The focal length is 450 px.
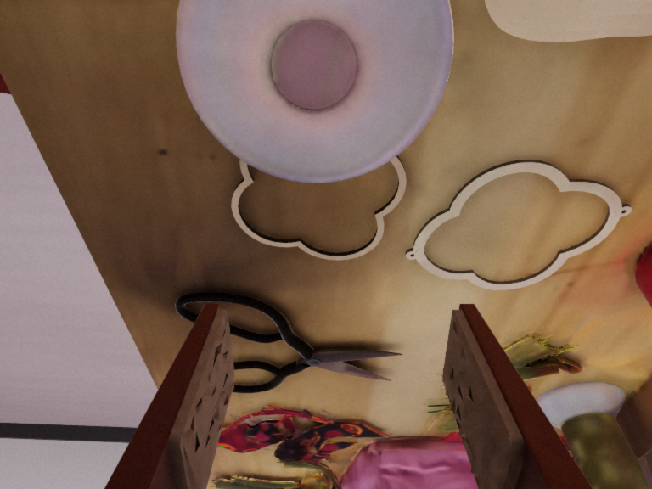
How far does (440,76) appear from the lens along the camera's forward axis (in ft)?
0.321

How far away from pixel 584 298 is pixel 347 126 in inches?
8.35

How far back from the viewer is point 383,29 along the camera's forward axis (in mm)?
92

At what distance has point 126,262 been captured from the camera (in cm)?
24.5

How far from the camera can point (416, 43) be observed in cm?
9.4

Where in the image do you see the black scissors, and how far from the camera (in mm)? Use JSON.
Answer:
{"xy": [308, 358], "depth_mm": 292}

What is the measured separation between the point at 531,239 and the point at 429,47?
0.157 m

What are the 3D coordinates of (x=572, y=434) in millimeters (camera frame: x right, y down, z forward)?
(176, 136, 319)

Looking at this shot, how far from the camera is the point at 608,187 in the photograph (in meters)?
0.196

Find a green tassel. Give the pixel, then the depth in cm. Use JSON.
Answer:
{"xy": [536, 351], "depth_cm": 28.5}

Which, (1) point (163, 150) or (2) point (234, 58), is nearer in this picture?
(2) point (234, 58)

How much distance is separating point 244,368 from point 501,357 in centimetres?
24.4

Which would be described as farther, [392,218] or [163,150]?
[392,218]

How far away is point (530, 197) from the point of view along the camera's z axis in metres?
0.204

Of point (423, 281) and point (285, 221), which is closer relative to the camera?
point (285, 221)

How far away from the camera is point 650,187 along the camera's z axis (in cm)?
19.8

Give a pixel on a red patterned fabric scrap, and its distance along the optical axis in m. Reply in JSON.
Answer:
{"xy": [268, 434], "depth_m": 0.377}

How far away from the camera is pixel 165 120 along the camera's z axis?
182 mm

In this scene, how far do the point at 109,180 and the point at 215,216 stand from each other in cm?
5.0

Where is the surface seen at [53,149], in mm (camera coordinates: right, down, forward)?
(-119, -41, 194)
